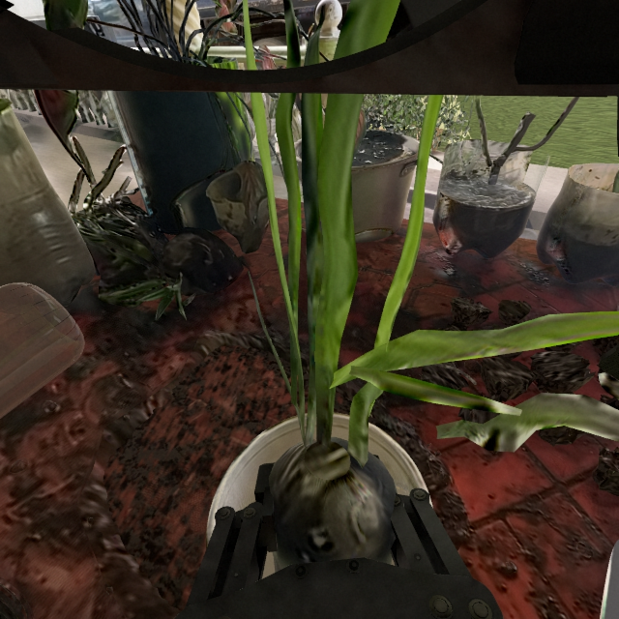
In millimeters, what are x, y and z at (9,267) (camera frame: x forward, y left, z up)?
(343, 288, 40)

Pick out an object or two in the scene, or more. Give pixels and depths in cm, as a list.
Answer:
- cut plastic bottle planter [462,220]: 40.6 cm

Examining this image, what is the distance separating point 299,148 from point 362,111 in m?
0.093

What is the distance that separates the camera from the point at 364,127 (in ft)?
1.501

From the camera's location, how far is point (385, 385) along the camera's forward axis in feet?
0.238

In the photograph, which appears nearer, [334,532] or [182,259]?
[334,532]

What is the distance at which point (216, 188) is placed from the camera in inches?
15.35

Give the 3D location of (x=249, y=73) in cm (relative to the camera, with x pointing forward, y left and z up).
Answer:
(1.5, 0.3, 1.0)

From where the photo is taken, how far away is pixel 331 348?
11.4cm

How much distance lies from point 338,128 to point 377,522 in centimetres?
12.6

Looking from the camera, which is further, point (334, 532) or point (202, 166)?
point (202, 166)

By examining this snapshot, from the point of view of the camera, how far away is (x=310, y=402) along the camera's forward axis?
135mm

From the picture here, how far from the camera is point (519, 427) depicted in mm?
139

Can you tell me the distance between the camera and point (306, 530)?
129 mm

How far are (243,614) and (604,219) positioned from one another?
416 millimetres

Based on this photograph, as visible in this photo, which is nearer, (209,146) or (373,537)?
(373,537)

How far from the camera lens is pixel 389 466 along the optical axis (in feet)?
0.638

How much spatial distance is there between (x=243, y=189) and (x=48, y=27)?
0.202 m
